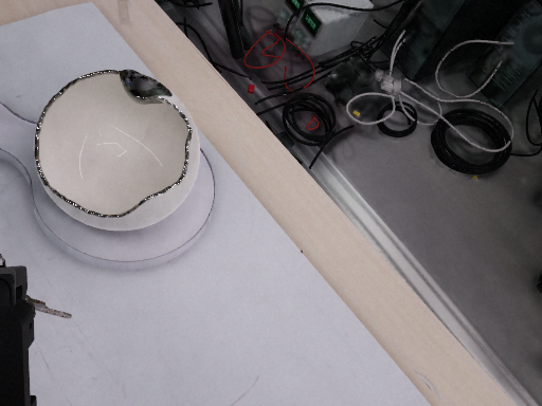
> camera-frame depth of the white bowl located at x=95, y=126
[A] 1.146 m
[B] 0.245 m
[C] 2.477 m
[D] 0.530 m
[D]
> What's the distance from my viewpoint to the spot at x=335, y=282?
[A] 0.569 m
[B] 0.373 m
[A]
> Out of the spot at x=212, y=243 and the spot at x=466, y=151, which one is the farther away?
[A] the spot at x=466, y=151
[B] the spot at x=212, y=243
[A]
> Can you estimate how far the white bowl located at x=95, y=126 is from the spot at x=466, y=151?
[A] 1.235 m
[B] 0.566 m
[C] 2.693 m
[A]
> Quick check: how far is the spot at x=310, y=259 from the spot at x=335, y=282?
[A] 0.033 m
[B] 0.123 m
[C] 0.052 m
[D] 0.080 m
[A]
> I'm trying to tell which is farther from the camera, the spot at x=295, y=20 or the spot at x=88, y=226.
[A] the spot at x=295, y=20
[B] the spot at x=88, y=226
[A]
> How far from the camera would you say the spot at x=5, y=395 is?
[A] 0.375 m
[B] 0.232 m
[B]
